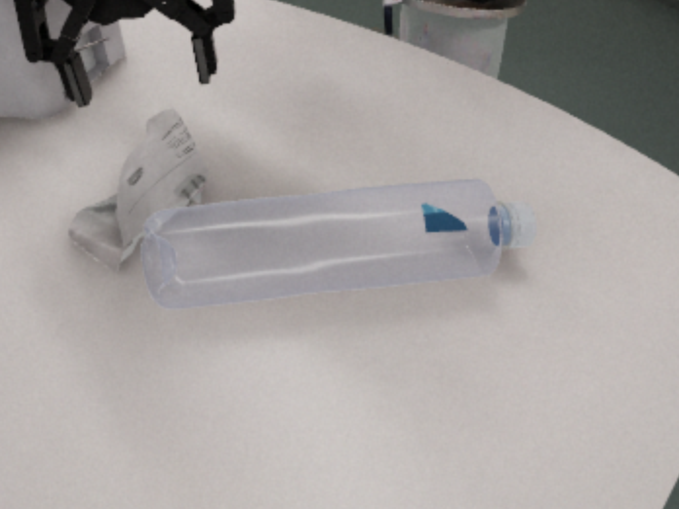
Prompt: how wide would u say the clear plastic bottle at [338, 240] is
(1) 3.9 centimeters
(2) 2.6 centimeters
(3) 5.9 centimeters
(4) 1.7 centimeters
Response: (3) 5.9 centimeters

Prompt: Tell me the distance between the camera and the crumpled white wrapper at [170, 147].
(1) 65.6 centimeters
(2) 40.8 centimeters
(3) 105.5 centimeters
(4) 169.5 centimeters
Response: (2) 40.8 centimeters

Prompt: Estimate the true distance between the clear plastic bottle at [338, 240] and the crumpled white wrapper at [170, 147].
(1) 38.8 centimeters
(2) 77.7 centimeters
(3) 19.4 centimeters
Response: (3) 19.4 centimeters

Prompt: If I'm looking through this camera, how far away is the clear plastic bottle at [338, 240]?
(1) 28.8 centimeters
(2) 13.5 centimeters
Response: (1) 28.8 centimeters

